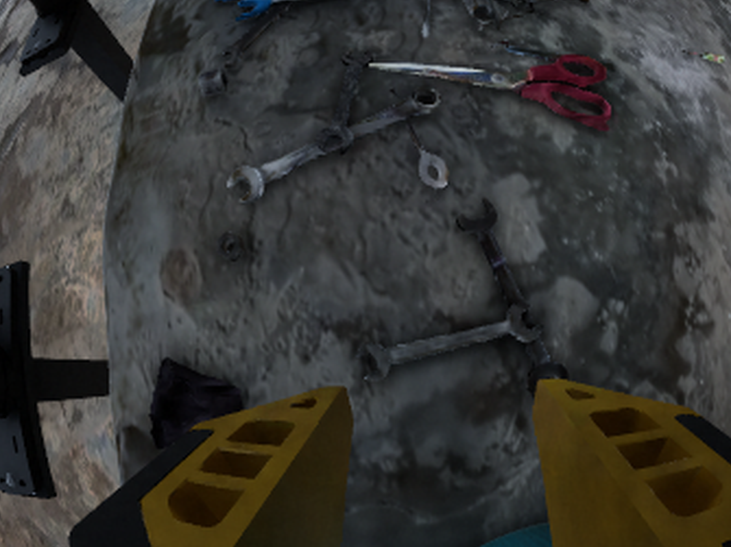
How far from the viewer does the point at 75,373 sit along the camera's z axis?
1.178ft

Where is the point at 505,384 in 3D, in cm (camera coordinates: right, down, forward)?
(9.6, 7.8, 26.7)

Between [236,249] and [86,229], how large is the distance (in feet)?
2.523

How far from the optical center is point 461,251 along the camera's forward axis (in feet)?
0.928

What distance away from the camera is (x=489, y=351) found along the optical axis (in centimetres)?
27.1

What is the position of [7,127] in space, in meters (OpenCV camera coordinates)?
(-1.284, -0.499, 0.999)

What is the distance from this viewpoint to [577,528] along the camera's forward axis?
58 mm

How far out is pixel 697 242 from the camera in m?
0.273

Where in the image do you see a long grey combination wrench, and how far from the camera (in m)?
[267, 175], 0.295 m

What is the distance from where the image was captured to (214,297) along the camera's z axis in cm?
28.3

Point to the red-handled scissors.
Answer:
(430, 68)

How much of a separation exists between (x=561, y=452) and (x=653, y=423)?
0.064 ft

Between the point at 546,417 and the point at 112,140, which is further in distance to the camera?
the point at 112,140

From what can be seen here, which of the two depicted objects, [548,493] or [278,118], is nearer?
[548,493]

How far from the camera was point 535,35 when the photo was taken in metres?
0.315

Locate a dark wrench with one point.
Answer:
[502,280]

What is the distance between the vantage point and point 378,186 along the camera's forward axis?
0.294m

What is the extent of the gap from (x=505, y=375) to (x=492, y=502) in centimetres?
9.4

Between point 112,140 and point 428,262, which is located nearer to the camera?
point 428,262

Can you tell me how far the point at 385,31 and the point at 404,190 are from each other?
161mm
